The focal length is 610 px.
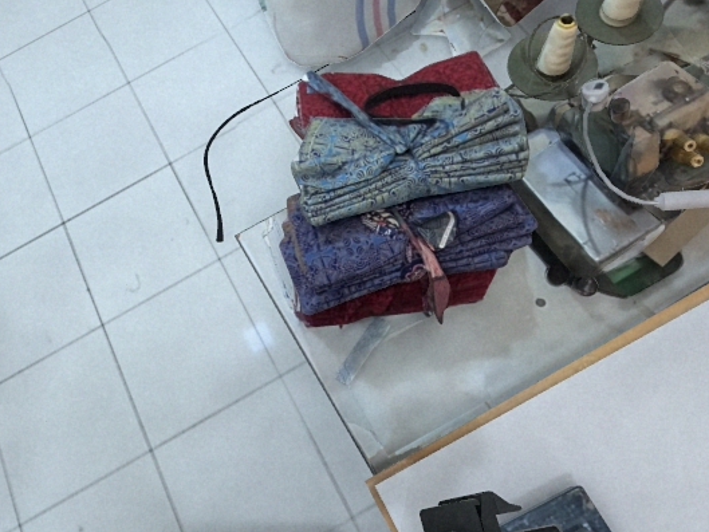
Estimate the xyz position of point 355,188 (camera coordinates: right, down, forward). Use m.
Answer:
(-0.005, -0.098, 0.763)

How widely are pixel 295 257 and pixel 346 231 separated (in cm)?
7.8

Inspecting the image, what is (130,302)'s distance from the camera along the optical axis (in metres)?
1.74

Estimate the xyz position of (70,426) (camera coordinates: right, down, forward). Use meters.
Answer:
(-0.792, 0.440, 1.620)

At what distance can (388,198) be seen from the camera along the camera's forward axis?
2.523ft

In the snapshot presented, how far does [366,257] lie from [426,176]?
0.13 metres

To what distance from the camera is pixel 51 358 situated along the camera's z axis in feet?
5.55

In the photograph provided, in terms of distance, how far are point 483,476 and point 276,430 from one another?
35.30 inches

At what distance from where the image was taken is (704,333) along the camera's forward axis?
82.5 centimetres

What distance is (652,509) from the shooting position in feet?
2.50

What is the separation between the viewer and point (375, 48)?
1980mm

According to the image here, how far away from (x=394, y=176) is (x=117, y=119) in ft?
4.99

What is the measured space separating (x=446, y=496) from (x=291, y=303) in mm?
370

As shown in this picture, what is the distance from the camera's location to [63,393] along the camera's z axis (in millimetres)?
1653

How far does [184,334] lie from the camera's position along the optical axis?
1690mm

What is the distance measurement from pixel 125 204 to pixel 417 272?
1.34 m

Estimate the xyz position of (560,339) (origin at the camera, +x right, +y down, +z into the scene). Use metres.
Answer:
(0.288, 0.104, 0.939)

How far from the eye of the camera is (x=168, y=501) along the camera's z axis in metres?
1.54
